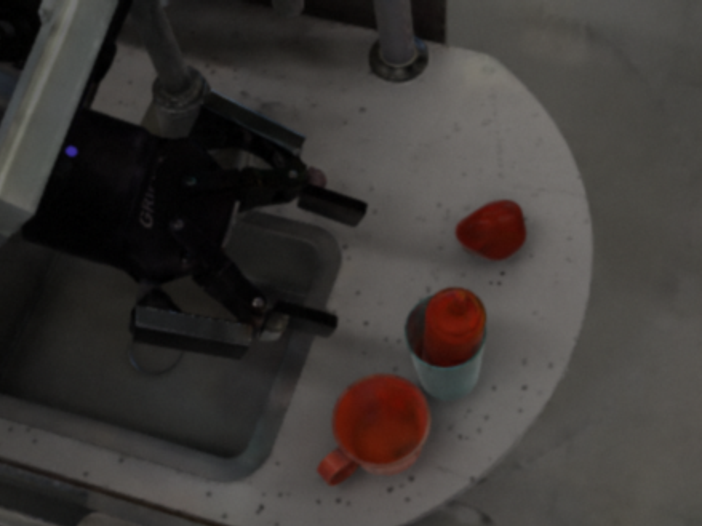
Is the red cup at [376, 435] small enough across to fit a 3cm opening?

no

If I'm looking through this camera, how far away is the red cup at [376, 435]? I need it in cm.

approximately 62.4cm

